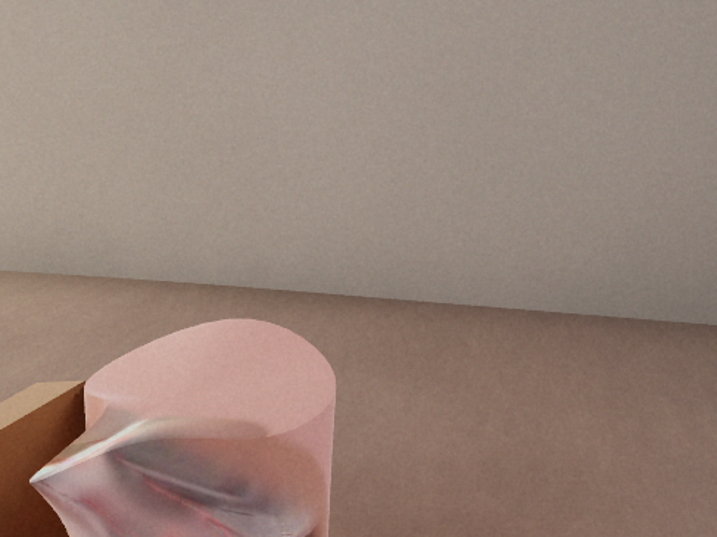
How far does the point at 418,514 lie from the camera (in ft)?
4.370

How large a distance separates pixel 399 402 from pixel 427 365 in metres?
0.247

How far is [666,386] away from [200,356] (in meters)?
1.309

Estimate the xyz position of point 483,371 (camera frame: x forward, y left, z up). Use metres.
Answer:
(1.987, -0.297, -0.256)

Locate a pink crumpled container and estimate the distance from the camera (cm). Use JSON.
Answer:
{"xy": [143, 509], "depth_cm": 81.8}

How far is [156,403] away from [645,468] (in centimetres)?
101.0

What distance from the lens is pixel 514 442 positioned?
5.321 ft

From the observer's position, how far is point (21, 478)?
1044 mm

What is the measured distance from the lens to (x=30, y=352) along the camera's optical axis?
1915mm

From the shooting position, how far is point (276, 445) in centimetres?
83.8

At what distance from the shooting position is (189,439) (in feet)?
2.667

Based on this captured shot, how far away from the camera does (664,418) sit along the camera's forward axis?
5.862ft

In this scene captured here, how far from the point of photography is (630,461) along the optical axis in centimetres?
157.8

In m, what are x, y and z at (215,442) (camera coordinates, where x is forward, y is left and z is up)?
(0.818, 0.148, -0.181)
